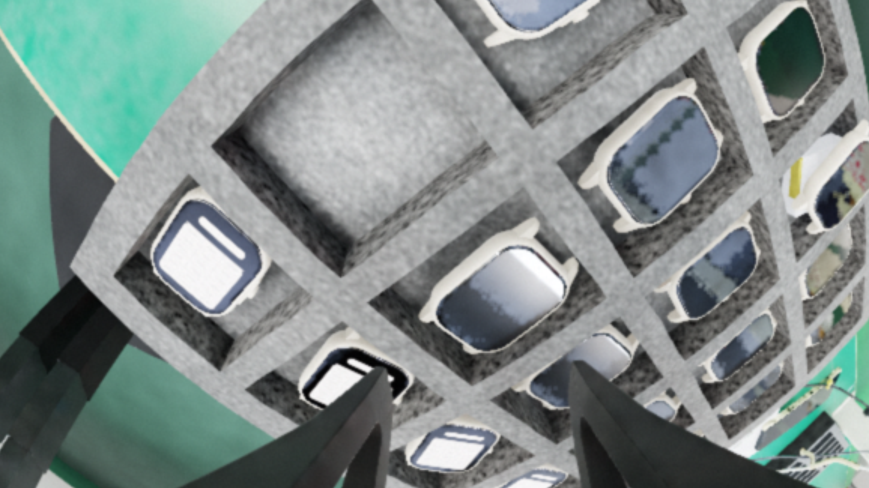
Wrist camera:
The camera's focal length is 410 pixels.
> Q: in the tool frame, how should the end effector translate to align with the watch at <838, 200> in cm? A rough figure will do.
17 cm right, then 3 cm up
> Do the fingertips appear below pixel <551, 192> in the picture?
Yes
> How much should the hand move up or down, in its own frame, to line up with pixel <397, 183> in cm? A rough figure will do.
4 cm up
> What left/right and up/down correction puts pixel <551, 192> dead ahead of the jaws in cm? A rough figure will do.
2 cm right, then 4 cm up
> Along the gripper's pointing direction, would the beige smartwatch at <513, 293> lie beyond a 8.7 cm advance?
No
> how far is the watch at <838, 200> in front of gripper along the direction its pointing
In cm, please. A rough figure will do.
About 5 cm
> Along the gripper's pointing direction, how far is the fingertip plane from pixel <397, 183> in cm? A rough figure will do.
About 5 cm
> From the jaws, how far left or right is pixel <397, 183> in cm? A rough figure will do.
3 cm left
